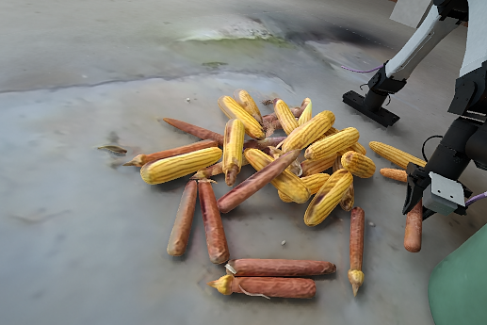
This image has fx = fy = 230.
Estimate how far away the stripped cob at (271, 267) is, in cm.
39.7
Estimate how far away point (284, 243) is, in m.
0.438
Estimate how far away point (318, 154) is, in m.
0.529
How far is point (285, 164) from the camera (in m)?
0.437
